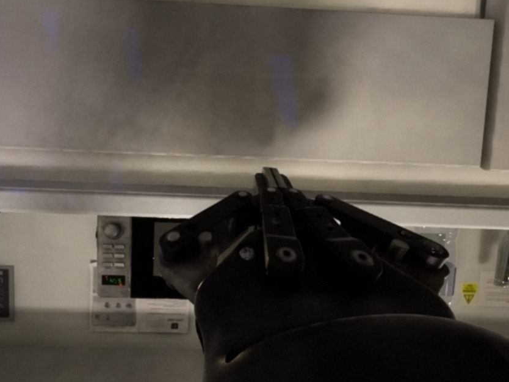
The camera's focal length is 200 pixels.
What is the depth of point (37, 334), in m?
0.787
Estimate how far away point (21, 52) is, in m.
0.195
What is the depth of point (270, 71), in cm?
20.0
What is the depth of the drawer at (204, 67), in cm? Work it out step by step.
True span ≈ 15.3 cm
Opposite edges: (201, 156), (207, 3)
Span in pixels = √((207 − 201)² + (156 − 3)²) = 153 px
Depth = focal length × true span / span in pixels = 200 × 15.3 / 153 = 20.0 cm
